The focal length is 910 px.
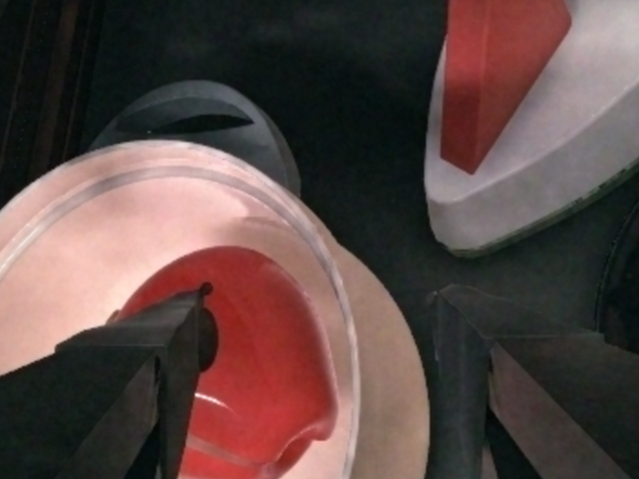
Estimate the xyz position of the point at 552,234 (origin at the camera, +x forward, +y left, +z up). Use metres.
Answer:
(0.219, -0.056, 0.001)

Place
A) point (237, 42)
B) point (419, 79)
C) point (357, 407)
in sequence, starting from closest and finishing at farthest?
1. point (357, 407)
2. point (419, 79)
3. point (237, 42)

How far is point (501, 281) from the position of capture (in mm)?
222

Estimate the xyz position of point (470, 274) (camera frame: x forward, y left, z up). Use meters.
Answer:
(0.225, -0.037, -0.009)

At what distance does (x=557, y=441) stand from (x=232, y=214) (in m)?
0.158

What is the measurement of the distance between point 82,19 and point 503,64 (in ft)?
0.550

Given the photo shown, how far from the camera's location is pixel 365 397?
6.52 inches

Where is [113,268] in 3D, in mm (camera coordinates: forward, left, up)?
(247, 56, -8)

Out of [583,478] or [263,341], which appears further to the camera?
[263,341]

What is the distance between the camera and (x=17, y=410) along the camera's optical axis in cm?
8.6

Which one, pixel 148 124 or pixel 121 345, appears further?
pixel 148 124

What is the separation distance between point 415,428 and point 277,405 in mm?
32

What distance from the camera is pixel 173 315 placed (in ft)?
0.397

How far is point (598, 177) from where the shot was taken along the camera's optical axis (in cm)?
20.8

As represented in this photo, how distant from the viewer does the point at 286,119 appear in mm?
261

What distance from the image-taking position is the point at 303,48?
266 millimetres

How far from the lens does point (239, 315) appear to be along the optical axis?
7.68 inches

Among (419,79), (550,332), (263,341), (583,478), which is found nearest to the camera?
(583,478)

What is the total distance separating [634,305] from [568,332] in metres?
0.099

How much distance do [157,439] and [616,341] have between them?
0.387 ft

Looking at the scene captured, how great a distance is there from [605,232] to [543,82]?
0.039 m

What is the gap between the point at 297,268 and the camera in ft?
0.794

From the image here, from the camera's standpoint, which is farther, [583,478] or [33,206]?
[33,206]
